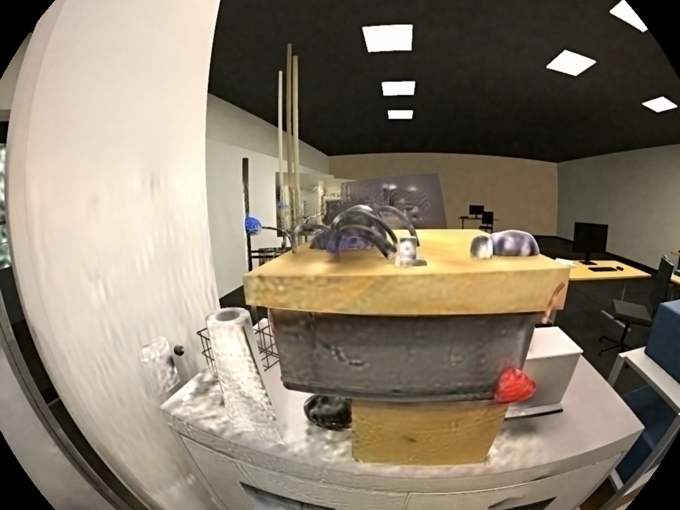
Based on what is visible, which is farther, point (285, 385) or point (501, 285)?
point (285, 385)

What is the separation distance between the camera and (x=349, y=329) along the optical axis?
0.250 meters

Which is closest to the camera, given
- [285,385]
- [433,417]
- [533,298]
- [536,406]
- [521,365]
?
[533,298]

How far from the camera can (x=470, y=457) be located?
0.250m

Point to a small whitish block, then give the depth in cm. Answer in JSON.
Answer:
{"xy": [402, 260], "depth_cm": 23.7}

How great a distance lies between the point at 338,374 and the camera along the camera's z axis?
26.5cm

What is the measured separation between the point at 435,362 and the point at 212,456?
0.438 metres

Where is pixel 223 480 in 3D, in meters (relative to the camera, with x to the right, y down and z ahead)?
(-0.244, 0.472, 0.369)

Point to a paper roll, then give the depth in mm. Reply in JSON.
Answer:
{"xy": [238, 351], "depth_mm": 315}

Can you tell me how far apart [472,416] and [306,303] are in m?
0.231

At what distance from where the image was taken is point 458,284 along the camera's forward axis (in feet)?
0.677

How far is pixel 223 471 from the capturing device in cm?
35.5

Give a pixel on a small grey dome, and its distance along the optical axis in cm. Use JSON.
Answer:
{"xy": [479, 250], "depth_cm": 23.2}

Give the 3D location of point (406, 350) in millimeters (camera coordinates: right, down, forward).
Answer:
(65, 94, 242)

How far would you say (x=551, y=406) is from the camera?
305mm

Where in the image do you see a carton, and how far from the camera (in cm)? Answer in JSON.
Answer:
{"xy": [462, 421], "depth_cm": 24.1}

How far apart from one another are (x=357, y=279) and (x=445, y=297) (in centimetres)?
7.8

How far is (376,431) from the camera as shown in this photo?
26.8 centimetres

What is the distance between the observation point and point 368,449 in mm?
279

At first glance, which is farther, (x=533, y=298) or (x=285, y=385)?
(x=285, y=385)

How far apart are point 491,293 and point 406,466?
0.272 m
